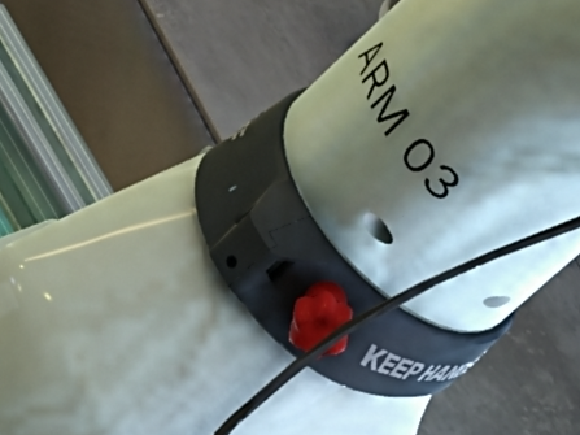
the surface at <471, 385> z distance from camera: 2.4 metres
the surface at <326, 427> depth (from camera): 1.9 metres
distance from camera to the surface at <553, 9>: 1.8 metres
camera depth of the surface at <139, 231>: 1.9 metres
